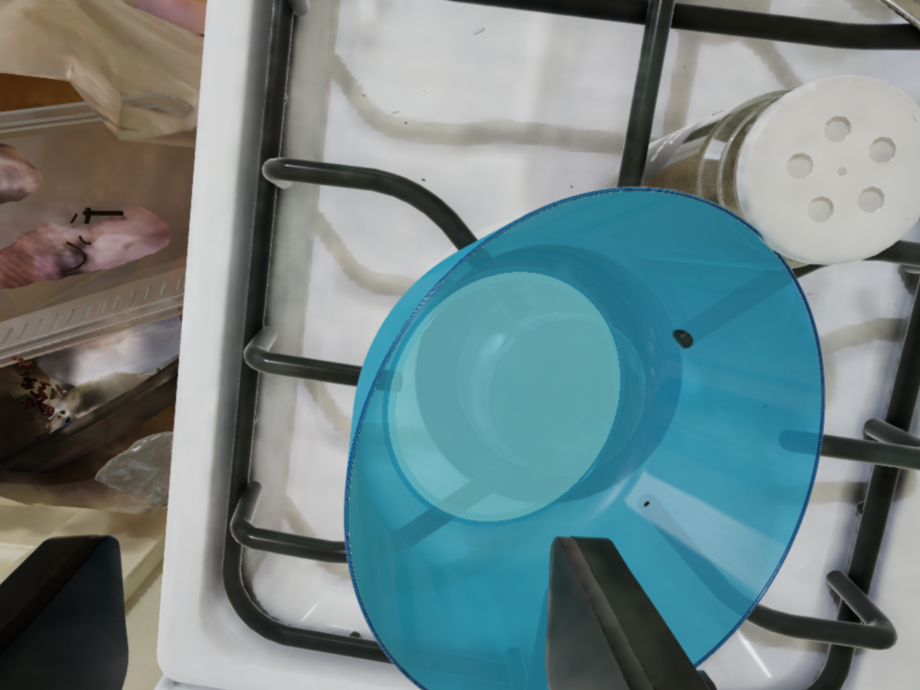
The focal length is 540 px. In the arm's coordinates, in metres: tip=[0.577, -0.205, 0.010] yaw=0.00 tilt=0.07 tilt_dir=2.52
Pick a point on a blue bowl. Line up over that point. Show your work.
Blue bowl: pixel (590, 391)
Where the gripper would land: (385, 410)
Offset right in the picture: about 0.061 m
Offset up in the picture: about 0.000 m
Picture right, in the arm's axes = (cos(yaw), sin(yaw)) = (cos(0.00), sin(0.00)) = (1.000, 0.000)
Picture up, in the arm's axes = (-sin(yaw), cos(yaw)) = (0.000, 1.000)
Move = offset right * picture right + offset up * picture up = 0.061 * (1.000, 0.000) + 0.000 * (0.000, 1.000) = (0.061, 0.000) m
Goal = tip + move = (0.577, -0.205) + (0.061, 0.000) = (0.638, -0.205) m
Distance to move = sqrt(0.061^2 + 0.000^2) = 0.061 m
Lined up before moving (within 0.02 m)? 0.061 >= 0.02, so no
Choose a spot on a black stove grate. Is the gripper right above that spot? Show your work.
Black stove grate: pixel (633, 160)
Where the gripper would land: (385, 410)
Offset right in the picture: about 0.069 m
Offset up in the picture: about 0.068 m
Picture right, in the arm's axes = (cos(yaw), sin(yaw)) = (cos(0.00), sin(0.00)) = (1.000, 0.000)
Picture up, in the arm's axes = (-sin(yaw), cos(yaw)) = (0.000, 1.000)
Move = offset right * picture right + offset up * picture up = 0.069 * (1.000, 0.000) + 0.068 * (0.000, 1.000) = (0.069, 0.068) m
Goal = tip + move = (0.577, -0.205) + (0.069, 0.068) = (0.646, -0.137) m
Distance to move = sqrt(0.069^2 + 0.068^2) = 0.097 m
Lined up (within 0.02 m)? 0.097 >= 0.02, so no
